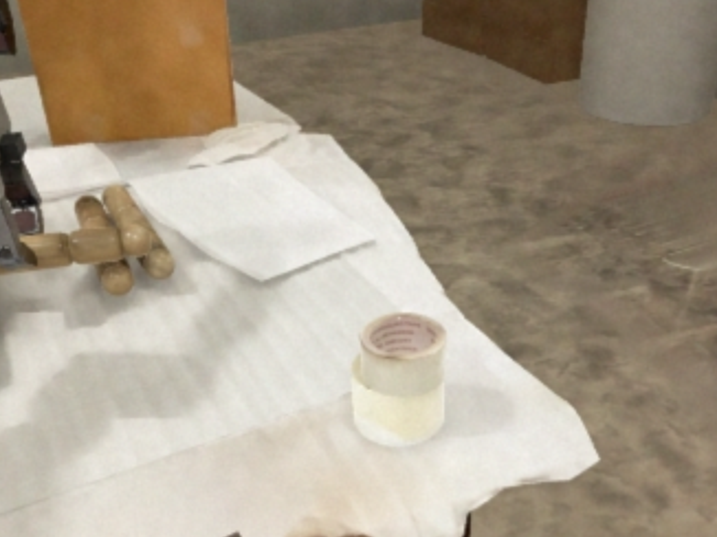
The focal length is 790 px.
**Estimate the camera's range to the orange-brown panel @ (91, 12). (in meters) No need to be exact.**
1.64 m

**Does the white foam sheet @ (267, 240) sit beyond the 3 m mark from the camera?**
nope

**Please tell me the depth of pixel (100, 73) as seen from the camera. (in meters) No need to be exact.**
1.70 m

